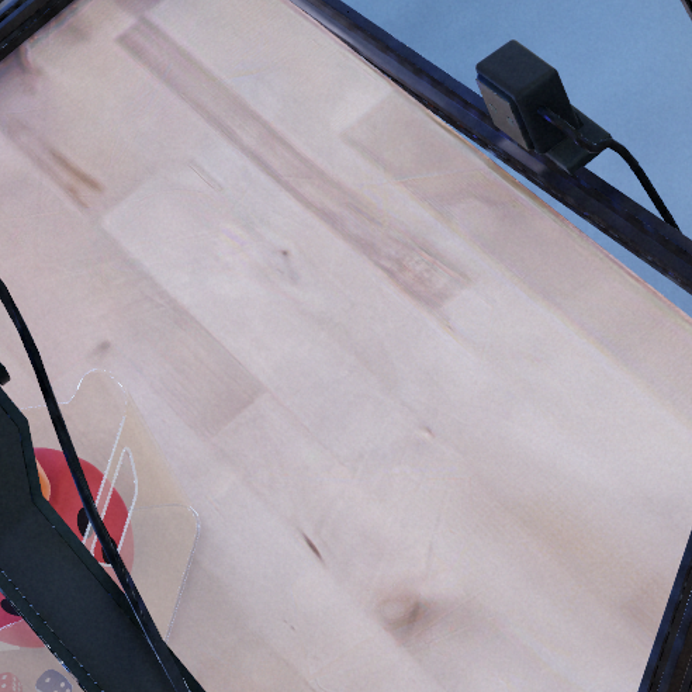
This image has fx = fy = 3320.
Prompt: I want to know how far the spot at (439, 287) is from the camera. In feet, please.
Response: The spot at (439, 287) sits about 6.1 ft away.

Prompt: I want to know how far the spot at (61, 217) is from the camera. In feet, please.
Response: The spot at (61, 217) sits about 6.8 ft away.

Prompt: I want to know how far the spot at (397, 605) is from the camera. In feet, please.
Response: The spot at (397, 605) sits about 5.6 ft away.

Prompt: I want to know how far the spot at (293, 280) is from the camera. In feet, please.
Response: The spot at (293, 280) sits about 6.3 ft away.

